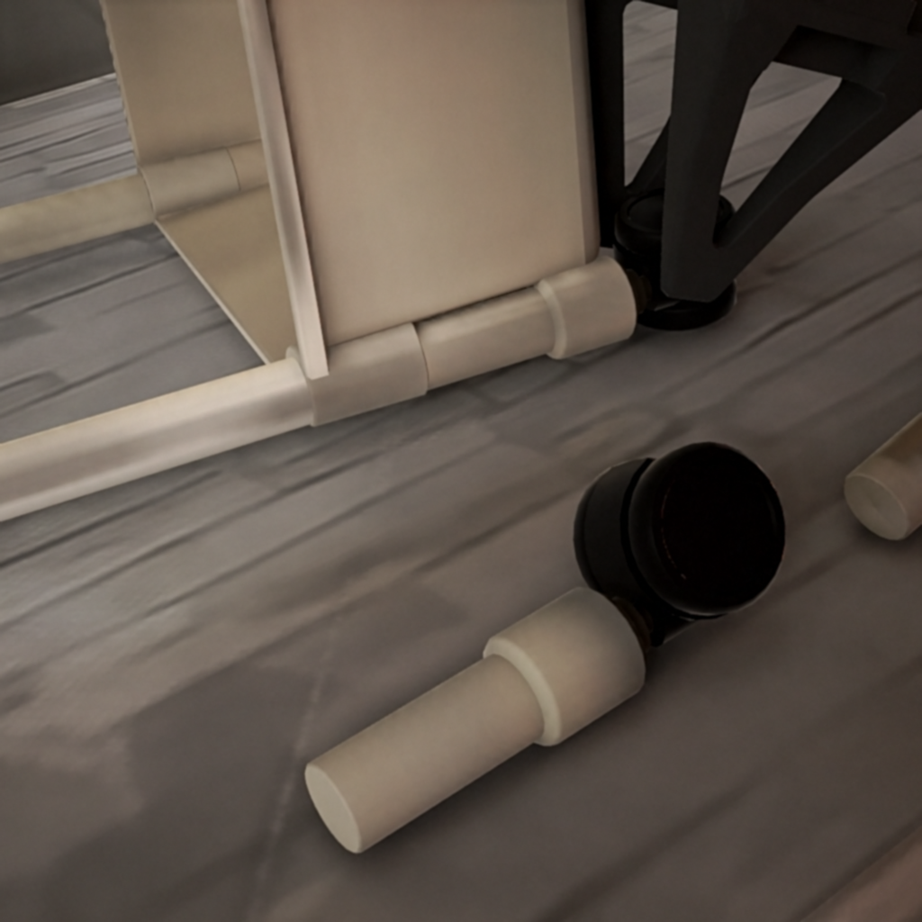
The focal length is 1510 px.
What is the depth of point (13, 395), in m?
0.39
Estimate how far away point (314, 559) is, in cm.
30.9
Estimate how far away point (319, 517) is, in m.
0.32
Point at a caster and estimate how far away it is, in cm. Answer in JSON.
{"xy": [664, 546], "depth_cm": 24.8}
